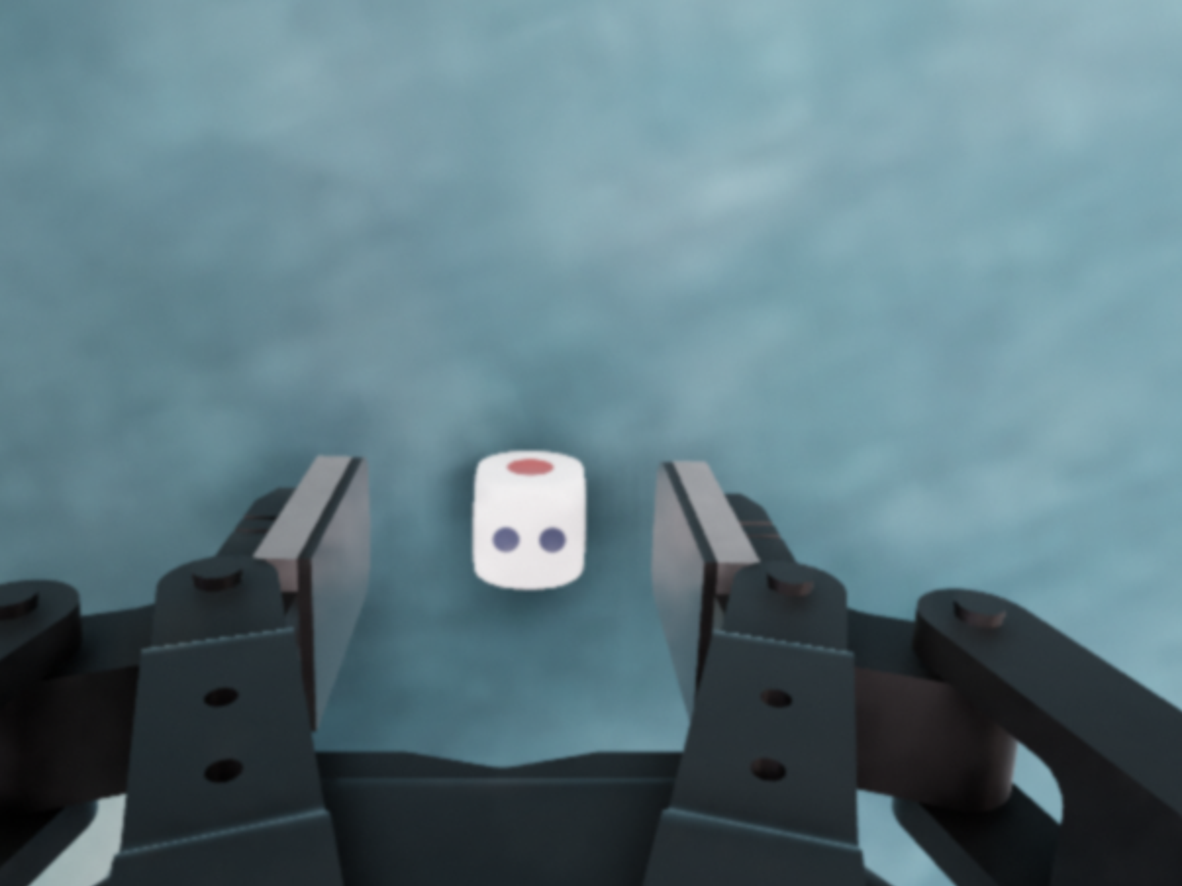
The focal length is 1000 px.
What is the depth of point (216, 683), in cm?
7.7
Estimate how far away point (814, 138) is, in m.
0.158
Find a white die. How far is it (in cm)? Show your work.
Location: (532, 551)
Opposite edges: (530, 450), (530, 587)
Apparent size = 587 - 450 = 137 px
True size: about 2.2 cm
Distance = focal length * true size / apparent size = 1000 * 2.2 / 137 = 16.1 cm
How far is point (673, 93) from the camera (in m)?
0.156
